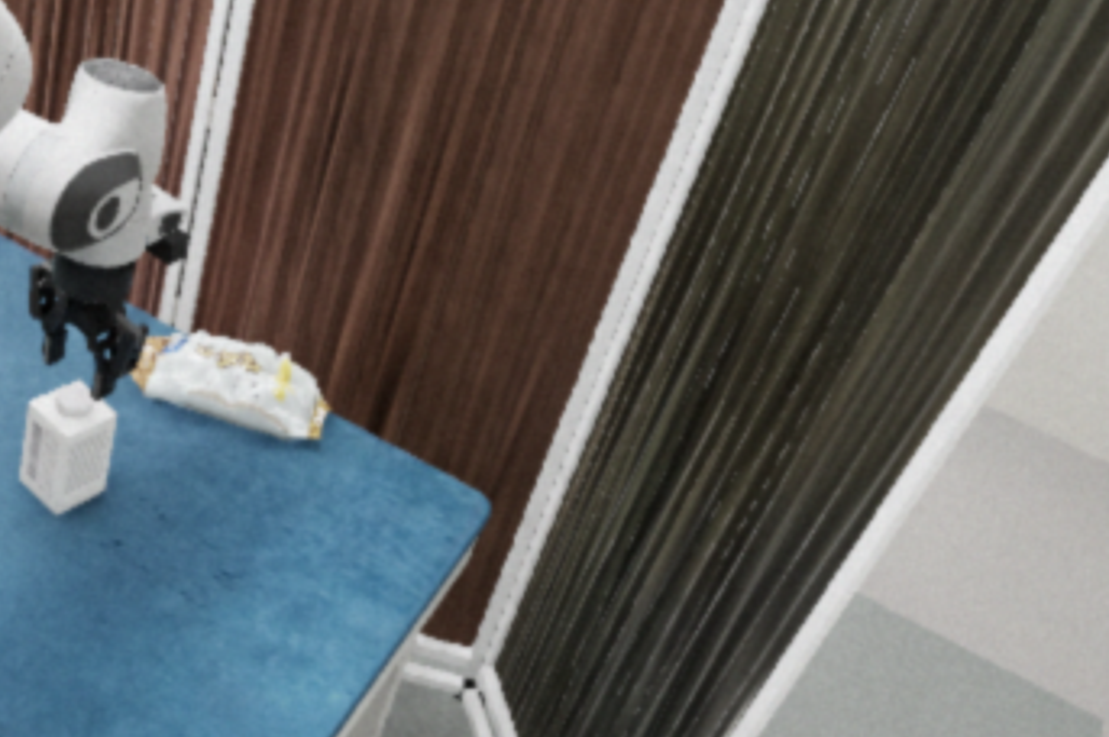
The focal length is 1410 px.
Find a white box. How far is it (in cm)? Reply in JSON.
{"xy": [69, 470], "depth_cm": 141.1}
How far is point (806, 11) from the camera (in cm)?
154.1
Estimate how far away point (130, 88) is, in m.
1.174
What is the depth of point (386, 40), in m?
1.726
